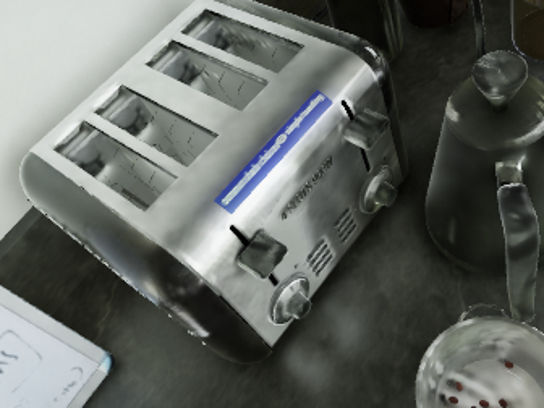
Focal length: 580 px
Q1. How far does the pot seen at (538,392) lie from the point of view of this shot?
A1. 46.0 cm.

Q2. More than 100 cm between the camera and pixel (0,38)?
A2. No.

Q3. whats closer to the camera pixel (463,110) or pixel (44,15)
A3. Pixel (463,110).

Q4. How far away from the viewer does the silver toaster seen at (303,146) sit?
A4. 46.5 cm.

Q5. whether pixel (378,327) is farther from the viewer than the dark grey kettle seen at (509,198)
A5. Yes.

Q6. Compute the norm of the vector from the dark grey kettle seen at (509,198) to the silver toaster seen at (303,146).
A6. 16.5 cm.

